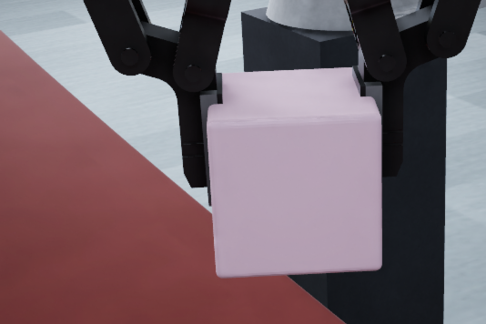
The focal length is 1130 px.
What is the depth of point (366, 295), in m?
1.091
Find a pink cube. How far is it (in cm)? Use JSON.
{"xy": [314, 160], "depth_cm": 32.6}
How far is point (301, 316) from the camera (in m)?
0.524
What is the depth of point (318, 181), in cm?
32.8
